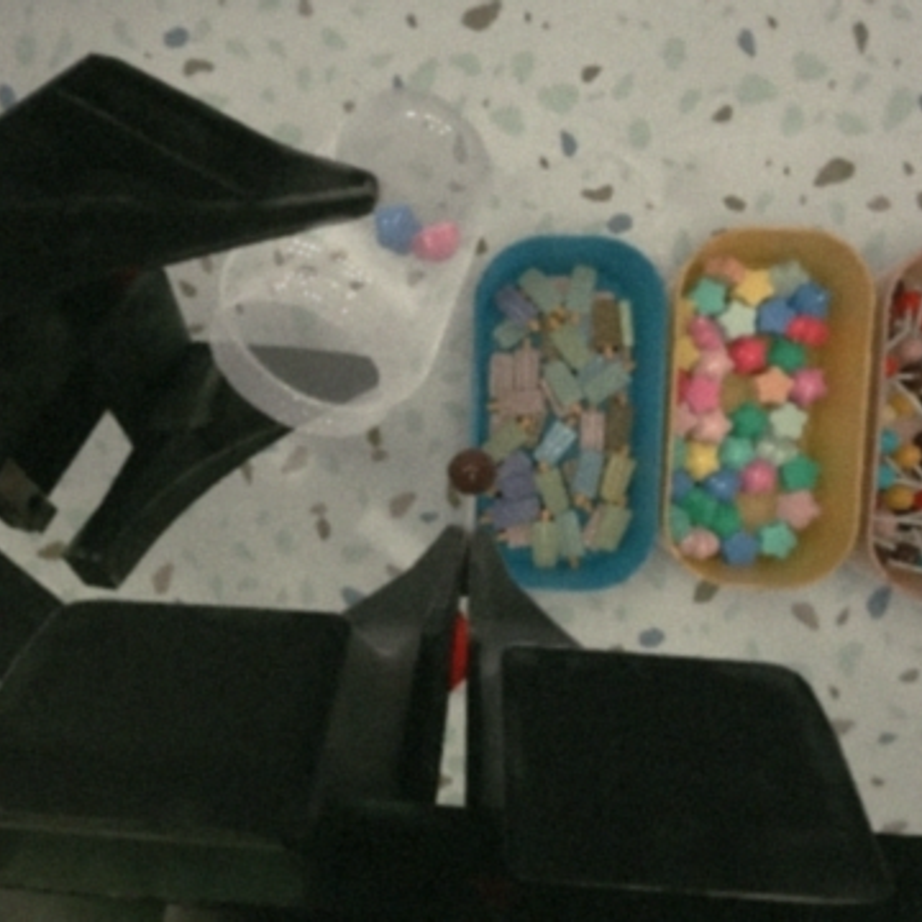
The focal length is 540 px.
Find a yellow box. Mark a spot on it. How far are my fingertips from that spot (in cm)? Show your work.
Where the fingertips would meet: pixel (469, 518), depth ≈ 14.6 cm
Yellow box: pixel (828, 544), depth ≈ 30.0 cm
Forward = object depth - fingertip depth = 30.0 - 14.6 = 15.4 cm
Right of the fingertips ≈ 19.9 cm
Down from the fingertips ≈ 3.1 cm
Total distance = √(forward² + right² + down²) = √(15.4² + 19.9² + 3.1²) = 25.4 cm
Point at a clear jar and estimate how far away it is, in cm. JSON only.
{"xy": [393, 295], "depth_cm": 15.5}
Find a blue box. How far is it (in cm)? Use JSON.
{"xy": [644, 300], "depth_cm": 30.9}
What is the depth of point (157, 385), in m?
0.203
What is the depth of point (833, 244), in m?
0.283
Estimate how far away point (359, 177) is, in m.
0.160
